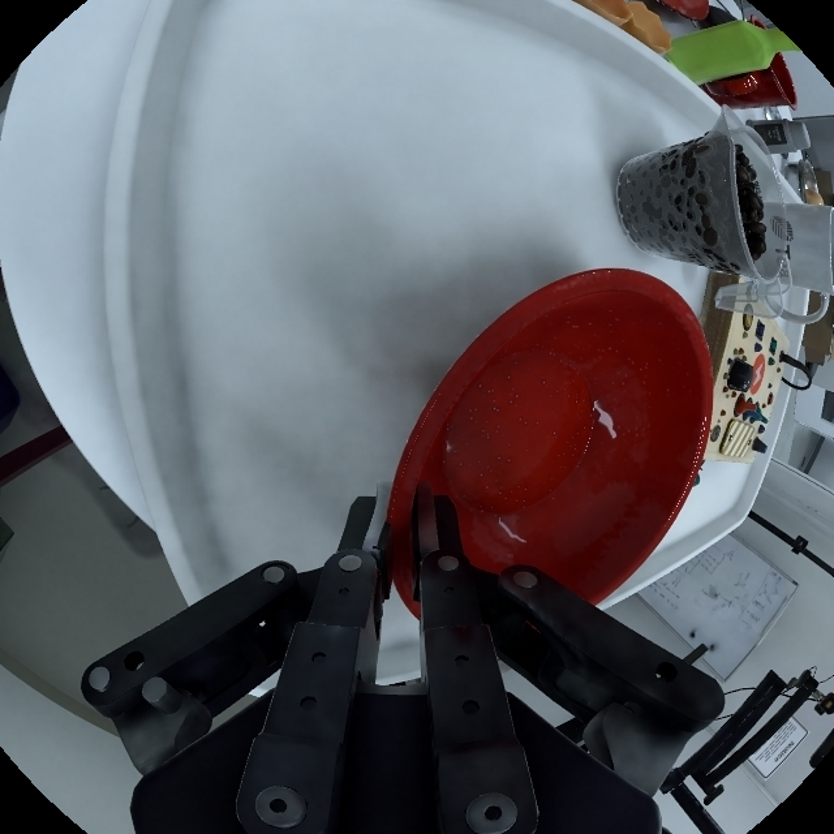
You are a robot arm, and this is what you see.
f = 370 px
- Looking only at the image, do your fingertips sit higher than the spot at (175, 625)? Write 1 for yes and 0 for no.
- 1
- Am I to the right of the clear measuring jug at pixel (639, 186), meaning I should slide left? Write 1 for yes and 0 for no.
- 0
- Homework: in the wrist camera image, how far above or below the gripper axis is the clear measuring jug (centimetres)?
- 13.7 centimeters up
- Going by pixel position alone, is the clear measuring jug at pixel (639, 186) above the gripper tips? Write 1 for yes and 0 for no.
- 1
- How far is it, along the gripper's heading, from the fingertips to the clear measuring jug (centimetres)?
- 7.4 centimeters
